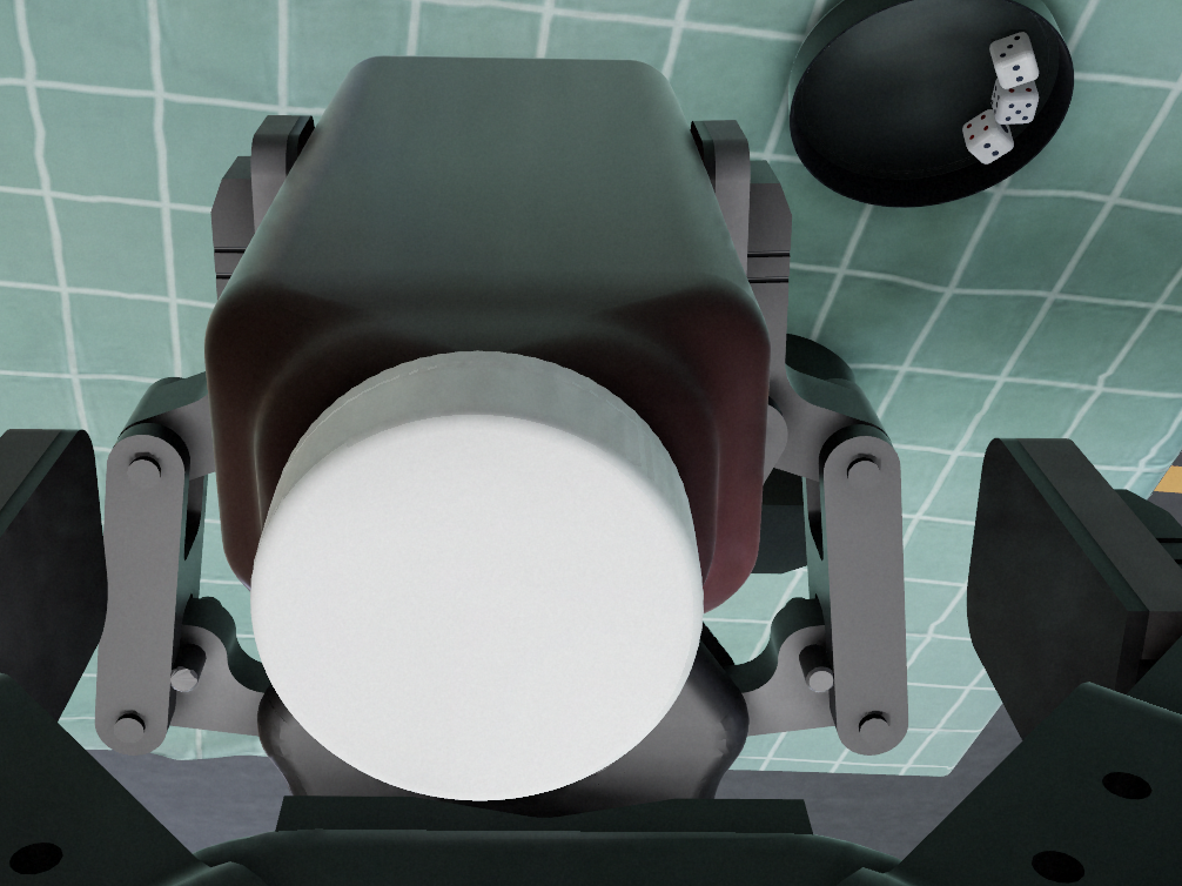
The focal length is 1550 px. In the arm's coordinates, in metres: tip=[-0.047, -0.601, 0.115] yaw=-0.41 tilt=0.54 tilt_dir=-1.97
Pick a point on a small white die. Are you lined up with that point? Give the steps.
Small white die: pixel (980, 138)
Spot straight below the gripper: (537, 226)
Offset right in the image ≈ 0.138 m
Offset up in the image ≈ -0.192 m (measured parallel to the ground, though from here the point appears above the landing spot)
Image right, in the arm's axes = (cos(yaw), sin(yaw)) = (cos(-0.41), sin(-0.41)) = (0.917, -0.399)
Image up, in the arm's axes = (-sin(yaw), cos(yaw)) = (0.399, 0.917)
Move = offset right × image right + offset up × image up = 0.138 × (0.917, -0.399) + (-0.192) × (0.399, 0.917) = (0.050, -0.231) m
Goal = tip + move = (-0.047, -0.601) + (0.050, -0.231) = (0.003, -0.832) m
Distance to move = √(0.050² + (-0.231)²) = 0.236 m
Lined up (within 0.02 m)? 0.236 ≥ 0.02, so no
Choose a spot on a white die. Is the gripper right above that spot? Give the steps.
White die: pixel (1015, 58)
Spot straight below the gripper: (537, 226)
Offset right in the image ≈ 0.141 m
Offset up in the image ≈ -0.161 m (measured parallel to the ground, though from here the point appears above the landing spot)
Image right, in the arm's axes = (cos(yaw), sin(yaw)) = (cos(-0.41), sin(-0.41)) = (0.917, -0.399)
Image up, in the arm's axes = (-sin(yaw), cos(yaw)) = (0.399, 0.917)
Move = offset right × image right + offset up × image up = 0.141 × (0.917, -0.399) + (-0.161) × (0.399, 0.917) = (0.065, -0.204) m
Goal = tip + move = (-0.047, -0.601) + (0.065, -0.204) = (0.018, -0.805) m
Distance to move = √(0.065² + (-0.204)²) = 0.214 m
Lined up (within 0.02 m)? 0.214 ≥ 0.02, so no
